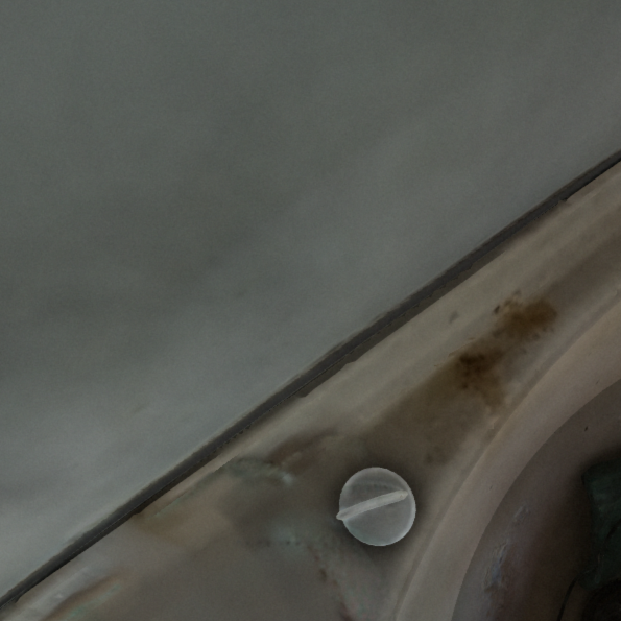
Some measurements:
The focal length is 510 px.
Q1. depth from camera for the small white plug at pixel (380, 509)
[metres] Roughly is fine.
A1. Approx. 0.15 metres.

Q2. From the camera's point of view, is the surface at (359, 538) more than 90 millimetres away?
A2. Yes.

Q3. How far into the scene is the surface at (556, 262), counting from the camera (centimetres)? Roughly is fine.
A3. Approx. 17 centimetres.

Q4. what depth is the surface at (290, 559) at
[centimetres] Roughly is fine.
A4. Approx. 16 centimetres.

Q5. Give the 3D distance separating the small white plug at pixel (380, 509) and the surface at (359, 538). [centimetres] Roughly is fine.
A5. Approx. 1 centimetre.

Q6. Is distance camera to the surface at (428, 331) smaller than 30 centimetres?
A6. Yes.

